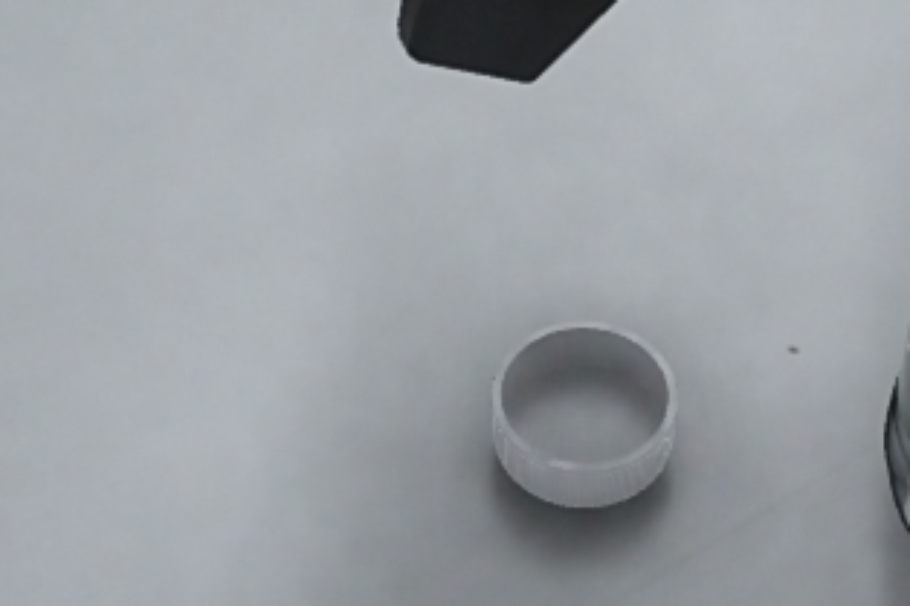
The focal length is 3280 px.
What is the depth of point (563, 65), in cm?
61.4
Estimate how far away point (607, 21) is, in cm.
62.0
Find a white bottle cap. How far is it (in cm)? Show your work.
Location: (549, 416)
Endpoints: (585, 321), (585, 506)
Size in the image = 506 − 321 = 185 px
True size ≈ 3.3 cm
Distance from the camera = focal length × true size / size in the image = 3280 × 3.3 / 185 = 58.5 cm
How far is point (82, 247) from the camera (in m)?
0.59
